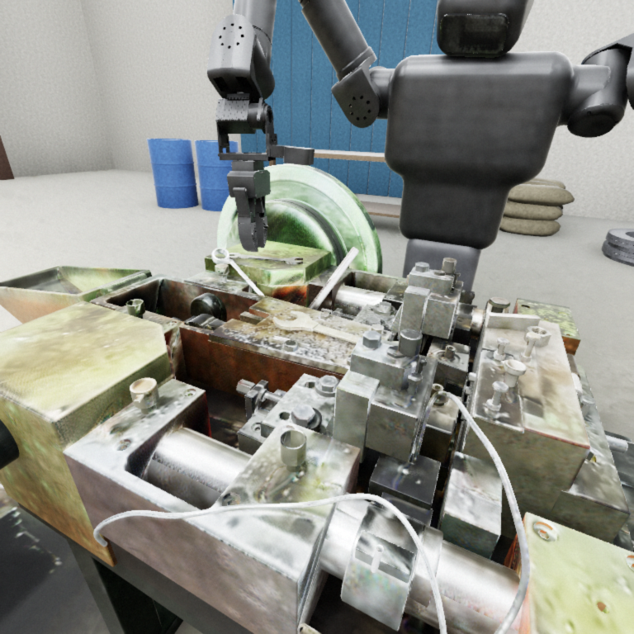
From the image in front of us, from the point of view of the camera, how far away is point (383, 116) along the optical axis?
848mm

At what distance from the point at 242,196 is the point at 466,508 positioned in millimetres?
586

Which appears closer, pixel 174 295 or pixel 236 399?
pixel 236 399

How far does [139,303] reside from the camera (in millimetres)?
588

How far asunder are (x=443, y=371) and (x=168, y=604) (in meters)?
0.48

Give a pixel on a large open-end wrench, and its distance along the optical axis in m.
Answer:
[300, 323], 0.589 m

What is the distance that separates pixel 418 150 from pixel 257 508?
2.497ft

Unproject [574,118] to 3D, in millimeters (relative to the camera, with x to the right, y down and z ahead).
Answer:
(483, -373, 685)

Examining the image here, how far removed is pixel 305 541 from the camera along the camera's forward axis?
11.32 inches

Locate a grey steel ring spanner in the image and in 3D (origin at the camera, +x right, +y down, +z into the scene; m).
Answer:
(214, 258), at (-0.216, -0.122, 0.766)

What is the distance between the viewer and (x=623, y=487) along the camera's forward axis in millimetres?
438

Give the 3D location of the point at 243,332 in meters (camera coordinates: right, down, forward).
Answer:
(-0.116, 0.024, 0.577)

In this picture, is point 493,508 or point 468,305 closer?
point 493,508

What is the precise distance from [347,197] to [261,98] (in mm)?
314

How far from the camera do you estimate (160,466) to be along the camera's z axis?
1.242 feet

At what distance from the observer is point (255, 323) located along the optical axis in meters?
0.66

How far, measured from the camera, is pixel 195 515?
0.30m

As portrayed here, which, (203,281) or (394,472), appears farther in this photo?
(203,281)

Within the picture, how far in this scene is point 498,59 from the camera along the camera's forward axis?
0.67 meters
